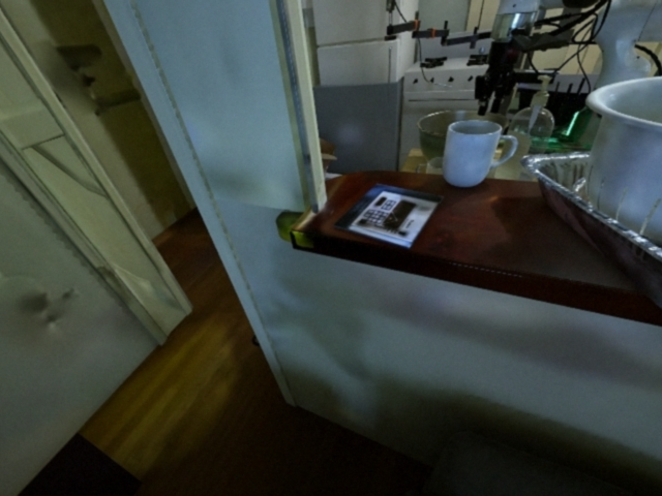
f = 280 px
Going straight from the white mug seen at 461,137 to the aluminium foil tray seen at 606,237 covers 9.4 inches.
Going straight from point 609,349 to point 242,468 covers 49.6 inches.
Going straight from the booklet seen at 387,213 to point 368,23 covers 95.9 inches.
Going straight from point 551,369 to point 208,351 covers 59.9 inches.
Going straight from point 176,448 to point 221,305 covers 30.8 inches.
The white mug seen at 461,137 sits 18.8 inches from the camera.
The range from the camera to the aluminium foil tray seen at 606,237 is 13.8 inches.
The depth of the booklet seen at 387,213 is 19.2 inches.
